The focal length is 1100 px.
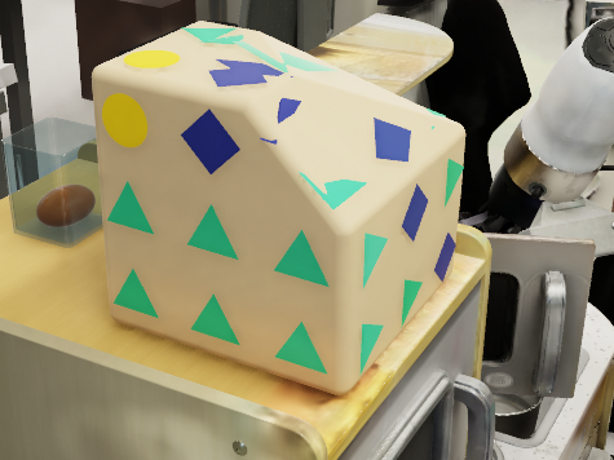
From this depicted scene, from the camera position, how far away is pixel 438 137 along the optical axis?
0.710 m

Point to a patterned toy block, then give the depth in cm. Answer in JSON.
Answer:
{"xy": [303, 264], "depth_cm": 62.6}

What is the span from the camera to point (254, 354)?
0.677 metres

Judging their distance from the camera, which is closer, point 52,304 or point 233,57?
point 233,57

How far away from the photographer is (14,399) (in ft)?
2.329

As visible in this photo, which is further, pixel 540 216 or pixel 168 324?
pixel 540 216

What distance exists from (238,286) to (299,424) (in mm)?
98

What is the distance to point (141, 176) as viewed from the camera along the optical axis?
66.4 centimetres

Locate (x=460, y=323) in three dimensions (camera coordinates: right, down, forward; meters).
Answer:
(0.112, 0.068, 0.799)

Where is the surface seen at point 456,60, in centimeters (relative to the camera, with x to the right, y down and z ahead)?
(28.2, -31.9, 205.4)

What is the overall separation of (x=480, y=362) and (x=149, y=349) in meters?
0.287

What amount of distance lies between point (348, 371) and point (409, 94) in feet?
5.242

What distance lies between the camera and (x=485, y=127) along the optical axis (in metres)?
2.155

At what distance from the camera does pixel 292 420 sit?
609mm

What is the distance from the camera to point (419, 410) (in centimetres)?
73.4

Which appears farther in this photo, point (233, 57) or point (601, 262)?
point (601, 262)

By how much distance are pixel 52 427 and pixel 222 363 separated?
0.117 metres

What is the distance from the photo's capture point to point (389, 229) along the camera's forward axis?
65.5 centimetres
